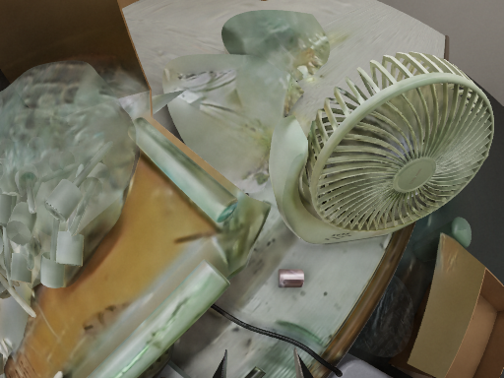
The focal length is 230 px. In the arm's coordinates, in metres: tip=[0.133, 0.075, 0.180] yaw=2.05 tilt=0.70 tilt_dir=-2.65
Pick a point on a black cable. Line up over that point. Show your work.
Black cable: pixel (256, 329)
Where the gripper would land: (257, 325)
Offset right in the picture ~ -0.001 m
Offset up in the picture ~ -0.003 m
Picture right, in the arm's axes = (cos(yaw), sin(yaw)) = (cos(2.05), sin(2.05)) = (-0.461, 0.887)
Picture up, in the arm's axes = (-sin(yaw), cos(yaw)) = (-0.887, -0.461)
Move = offset right * picture right + offset up * picture up = -0.001 * (-0.461, 0.887) + (-0.003) * (-0.887, -0.461) = (0.003, 0.000) m
New position = tip + move = (0.133, 0.075) + (0.003, 0.000) = (0.136, 0.075) m
Length of the move = sqrt(0.003**2 + 0.000**2) = 0.003 m
Lined up before moving (within 0.02 m)? 0.003 < 0.02, so yes
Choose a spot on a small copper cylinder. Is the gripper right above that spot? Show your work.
Small copper cylinder: pixel (286, 282)
Where the gripper would land: (257, 325)
Offset right in the picture ~ 0.030 m
Offset up in the picture ~ 0.046 m
Picture right, in the arm's axes = (cos(yaw), sin(yaw)) = (cos(2.05), sin(2.05)) = (-0.461, 0.887)
Picture up, in the arm's axes = (-sin(yaw), cos(yaw)) = (-0.887, -0.461)
Move = offset right * picture right + offset up * picture up = 0.030 * (-0.461, 0.887) + 0.046 * (-0.887, -0.461) = (-0.055, 0.005) m
New position = tip + move = (0.133, 0.075) + (-0.055, 0.005) = (0.078, 0.080) m
Length of the move = sqrt((-0.055)**2 + 0.005**2) = 0.055 m
Lined up (within 0.02 m)? 0.055 >= 0.02, so no
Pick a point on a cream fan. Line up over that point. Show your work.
Cream fan: pixel (411, 143)
Where the gripper would land: (257, 325)
Offset right in the picture ~ 0.111 m
Offset up in the picture ~ 0.122 m
Picture right, in the arm's axes = (cos(yaw), sin(yaw)) = (cos(2.05), sin(2.05)) = (-0.461, 0.887)
Picture up, in the arm's axes = (-sin(yaw), cos(yaw)) = (-0.887, -0.461)
Move = offset right * picture right + offset up * picture up = 0.111 * (-0.461, 0.887) + 0.122 * (-0.887, -0.461) = (-0.159, 0.042) m
New position = tip + move = (0.133, 0.075) + (-0.159, 0.042) = (-0.026, 0.117) m
Length of the move = sqrt((-0.159)**2 + 0.042**2) = 0.164 m
Lined up before moving (within 0.02 m)? 0.164 >= 0.02, so no
